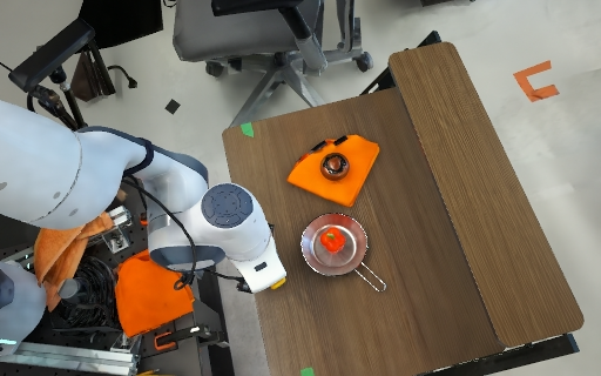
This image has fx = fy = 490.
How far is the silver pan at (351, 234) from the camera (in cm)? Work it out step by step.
Actual size ≈ 12.2 cm
Edge pixels: (339, 276), (356, 220)
Size in pixels = √((356 − 339)² + (276 − 220)²) = 59 px
Depth = focal length × actual size ÷ size in pixels = 490 × 12.2 ÷ 59 = 101.3 cm
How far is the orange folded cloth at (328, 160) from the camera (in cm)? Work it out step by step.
Actual size ≈ 13.9 cm
Edge pixels: (309, 151), (364, 178)
Size in pixels = √((364 − 309)² + (178 − 151)²) = 61 px
Depth = focal length × actual size ÷ size in pixels = 490 × 13.9 ÷ 61 = 111.7 cm
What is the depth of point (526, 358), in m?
0.868
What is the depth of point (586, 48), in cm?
203.2
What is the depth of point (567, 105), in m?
1.932
